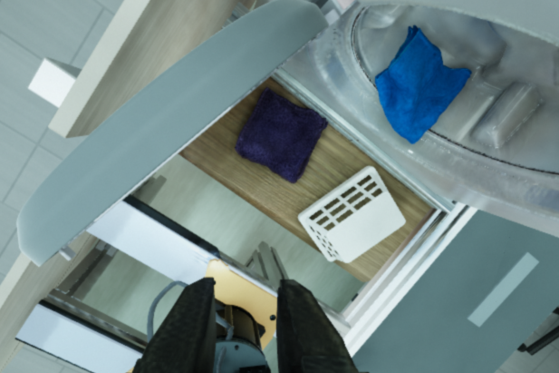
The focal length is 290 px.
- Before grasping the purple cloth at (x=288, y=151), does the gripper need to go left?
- no
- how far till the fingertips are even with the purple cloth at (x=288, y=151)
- 13.5 in
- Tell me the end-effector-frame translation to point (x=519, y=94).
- right by 10.8 in; up by 2.2 in; forward by 8.7 in
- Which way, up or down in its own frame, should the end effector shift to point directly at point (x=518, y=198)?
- down
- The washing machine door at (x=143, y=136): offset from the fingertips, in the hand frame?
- left by 1.4 in; up by 2.3 in; forward by 0.6 in
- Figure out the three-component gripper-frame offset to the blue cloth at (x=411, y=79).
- right by 6.8 in; up by 2.8 in; forward by 9.5 in
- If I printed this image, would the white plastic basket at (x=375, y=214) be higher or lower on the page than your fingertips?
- higher
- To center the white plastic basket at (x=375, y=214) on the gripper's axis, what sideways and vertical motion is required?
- right by 7.3 in; down by 4.5 in
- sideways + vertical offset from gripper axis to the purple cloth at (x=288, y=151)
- right by 2.4 in; down by 1.3 in
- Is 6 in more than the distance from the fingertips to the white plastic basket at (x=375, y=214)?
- no
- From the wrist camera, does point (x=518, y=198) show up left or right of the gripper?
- right
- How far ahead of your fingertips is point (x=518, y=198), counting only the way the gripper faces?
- 7.1 in
